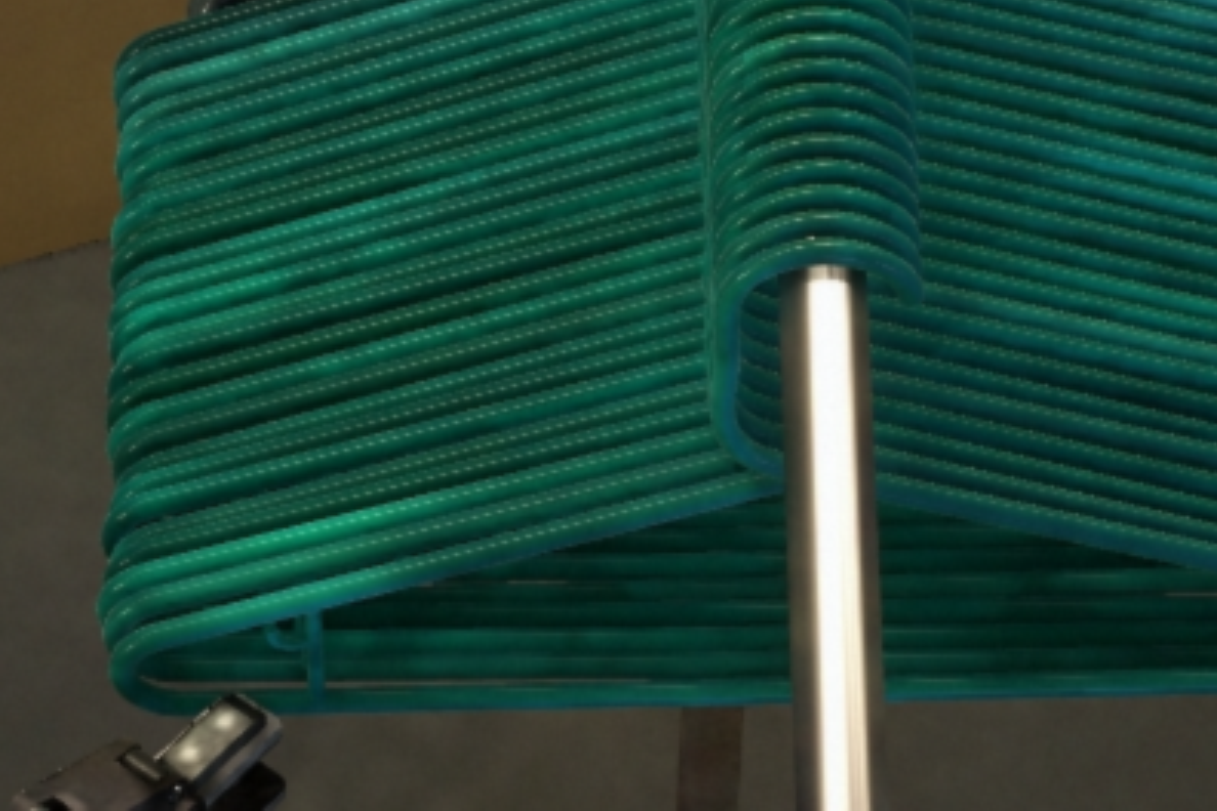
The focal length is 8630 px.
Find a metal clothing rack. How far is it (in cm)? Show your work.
Pixel: (828, 314)
Edges: (787, 539), (878, 536)
Size in pixels = sqrt((878 - 787)^2 + (539 - 536)^2) = 91 px
Actual size ≈ 2.6 cm
Distance from the camera = focal length * actual size / size in pixels = 8630 * 2.6 / 91 = 246.6 cm
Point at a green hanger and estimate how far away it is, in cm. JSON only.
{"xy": [133, 686], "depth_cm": 262.7}
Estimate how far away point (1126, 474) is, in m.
2.59
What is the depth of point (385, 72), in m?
2.70
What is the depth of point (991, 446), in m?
2.58
